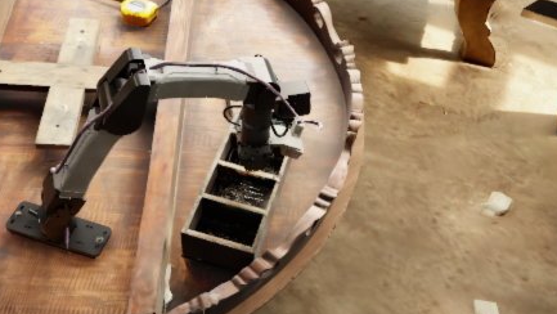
Please report the distance between the lens and the yellow tape measure at pixel (135, 8). Reply in plain English.
Answer:
The camera is 1.9 m from the yellow tape measure at pixel (135, 8).
Would you say the spot at pixel (268, 192) or the spot at pixel (331, 93) is farther from the camera? Reply in plain English.
Answer:
I'd go with the spot at pixel (331, 93).
what is distance of the wooden cross brace at pixel (79, 70) to the camera
Reply in plain English.
Answer:
I'd say 1.7 m.
Length of the straight line joining the spot at pixel (136, 287) and the spot at pixel (268, 192)? Reply in plain English.
Answer:
Estimated: 0.3 m.
For this image, determine the depth of the spot at pixel (225, 156). Reply in plain English.
Answer:
Somewhere near 1.6 m.
Given 3 m, is the spot at pixel (156, 66) nearer the camera than that? Answer yes or no.
Answer:
Yes.
